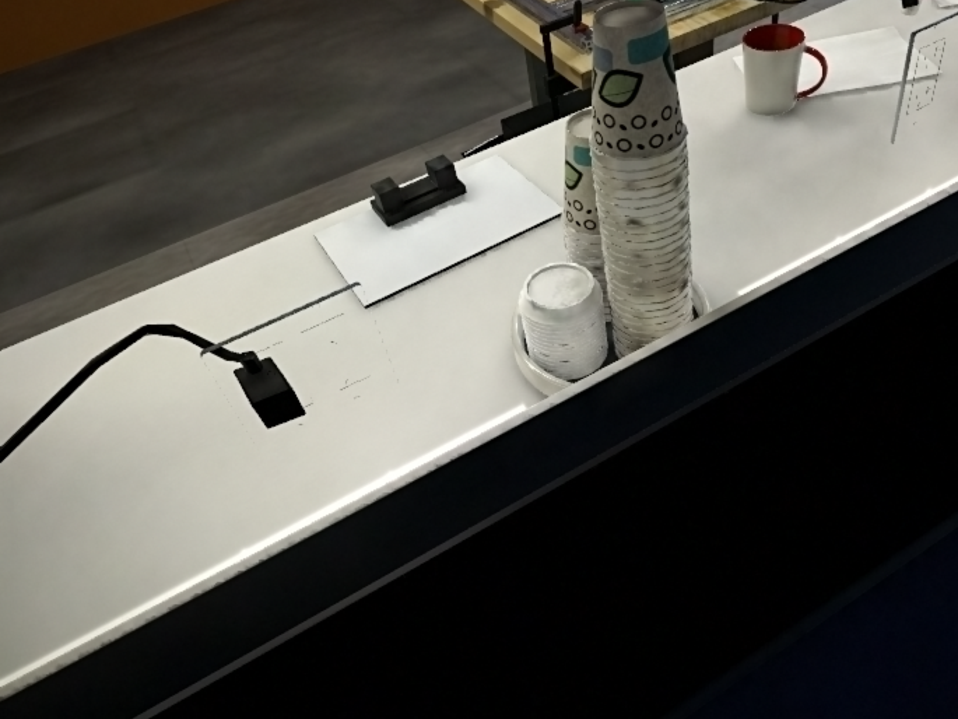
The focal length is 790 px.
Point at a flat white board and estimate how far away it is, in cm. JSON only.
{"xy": [434, 232], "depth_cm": 110.4}
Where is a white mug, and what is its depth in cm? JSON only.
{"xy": [775, 79], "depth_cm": 116.6}
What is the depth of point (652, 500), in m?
0.912
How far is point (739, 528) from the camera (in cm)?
107.6
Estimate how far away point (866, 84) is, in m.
1.234
